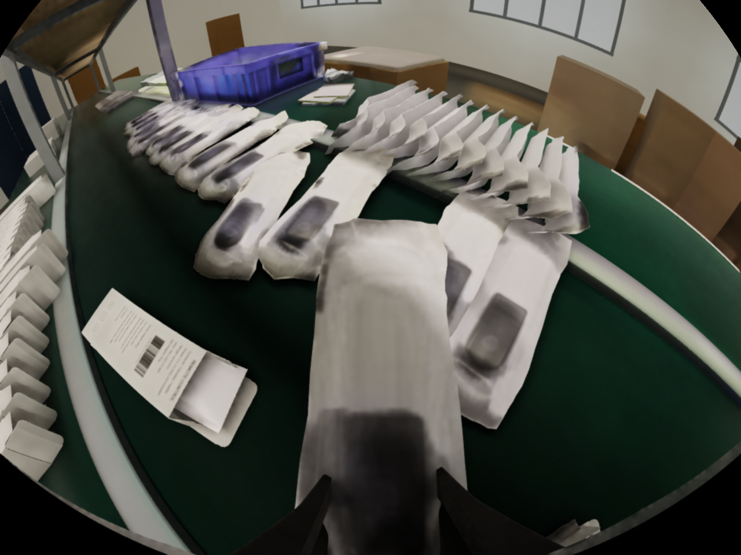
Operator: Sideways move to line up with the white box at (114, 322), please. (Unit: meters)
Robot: Left by 0.24 m.
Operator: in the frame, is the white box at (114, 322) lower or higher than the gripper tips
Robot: Higher.
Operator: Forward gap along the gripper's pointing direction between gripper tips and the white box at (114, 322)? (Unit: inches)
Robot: Approx. 4 in.
